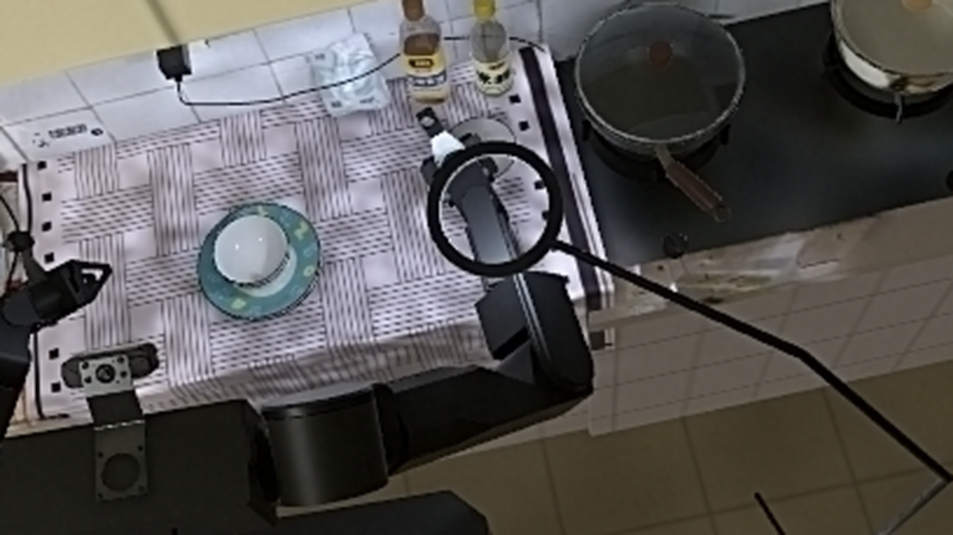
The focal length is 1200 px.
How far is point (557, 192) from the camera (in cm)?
137.5
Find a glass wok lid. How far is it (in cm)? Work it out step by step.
Pixel: (636, 80)
Opposite edges: (574, 73), (742, 73)
Size in pixels = 742 − 574 = 168 px
True size ≈ 25.7 cm
Distance from the camera = focal length × true size / size in pixels = 1200 × 25.7 / 168 = 183.6 cm
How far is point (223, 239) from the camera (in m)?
1.863
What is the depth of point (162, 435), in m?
1.233
